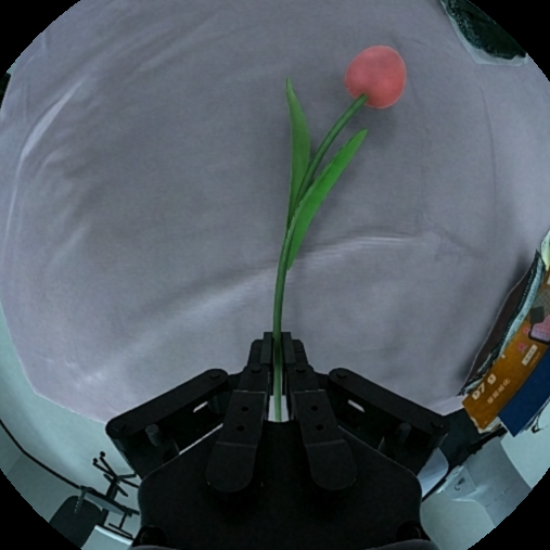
camera depth of the red tulip at 378,81 - 8.3 centimetres
range to the brown snack bag at 507,319 - 16.4 centimetres
the surface at 509,384 depth from viewpoint - 13.2 centimetres
nearer the camera, the surface at 295,352 or the surface at 349,420 - the surface at 349,420
